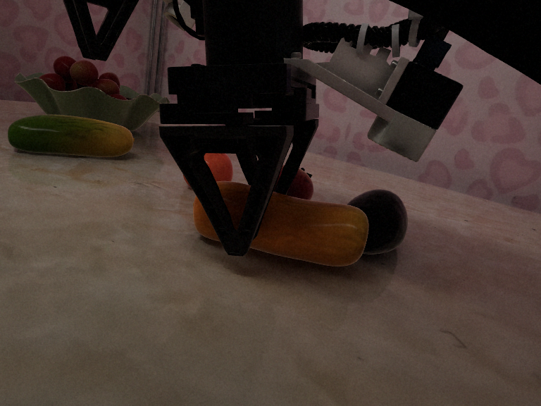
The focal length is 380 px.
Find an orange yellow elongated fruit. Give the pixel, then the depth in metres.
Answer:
[331, 228], 0.237 metres

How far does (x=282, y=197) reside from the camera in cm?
25.7

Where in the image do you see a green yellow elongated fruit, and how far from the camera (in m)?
[91,134], 0.412 m

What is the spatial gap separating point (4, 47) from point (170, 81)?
0.82m

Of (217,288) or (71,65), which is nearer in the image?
(217,288)

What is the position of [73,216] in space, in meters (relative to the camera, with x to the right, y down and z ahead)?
(-0.137, 0.010, 0.263)

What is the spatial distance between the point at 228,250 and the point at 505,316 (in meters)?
0.18

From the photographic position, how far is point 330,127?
0.81 metres

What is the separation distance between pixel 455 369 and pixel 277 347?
0.08 metres

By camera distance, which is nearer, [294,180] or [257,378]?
[257,378]

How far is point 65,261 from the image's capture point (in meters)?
0.20

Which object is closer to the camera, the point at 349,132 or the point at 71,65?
the point at 71,65

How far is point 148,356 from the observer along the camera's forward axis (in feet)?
0.49

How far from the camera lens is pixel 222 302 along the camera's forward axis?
0.634ft

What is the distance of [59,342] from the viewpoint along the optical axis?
5.77 inches

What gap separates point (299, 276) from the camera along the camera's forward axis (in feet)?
0.78

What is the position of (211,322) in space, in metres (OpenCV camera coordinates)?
(-0.027, 0.056, 0.176)

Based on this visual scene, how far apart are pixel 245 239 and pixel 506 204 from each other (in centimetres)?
60.1

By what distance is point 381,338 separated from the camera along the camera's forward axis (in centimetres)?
18.8
